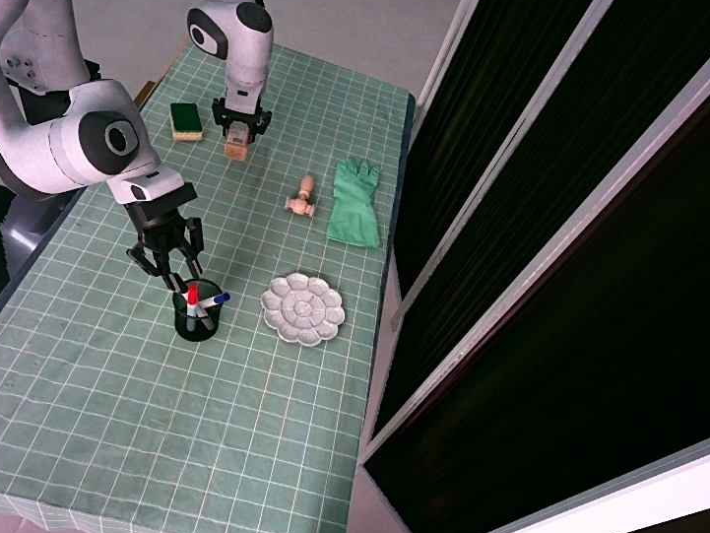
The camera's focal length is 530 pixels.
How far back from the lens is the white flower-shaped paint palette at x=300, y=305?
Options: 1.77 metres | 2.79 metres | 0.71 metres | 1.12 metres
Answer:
1.12 metres
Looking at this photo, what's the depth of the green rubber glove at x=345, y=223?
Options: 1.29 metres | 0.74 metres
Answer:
1.29 metres
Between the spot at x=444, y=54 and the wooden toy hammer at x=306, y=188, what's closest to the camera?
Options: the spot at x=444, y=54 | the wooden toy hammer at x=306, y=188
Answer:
the wooden toy hammer at x=306, y=188
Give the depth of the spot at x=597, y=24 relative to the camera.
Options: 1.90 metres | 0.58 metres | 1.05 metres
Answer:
1.05 metres
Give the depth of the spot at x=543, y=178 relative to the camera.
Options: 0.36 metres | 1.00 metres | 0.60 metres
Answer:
1.00 metres
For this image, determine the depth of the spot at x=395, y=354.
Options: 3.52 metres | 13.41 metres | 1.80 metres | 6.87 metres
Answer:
1.80 metres
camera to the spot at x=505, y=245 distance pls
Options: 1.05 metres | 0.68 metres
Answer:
1.05 metres
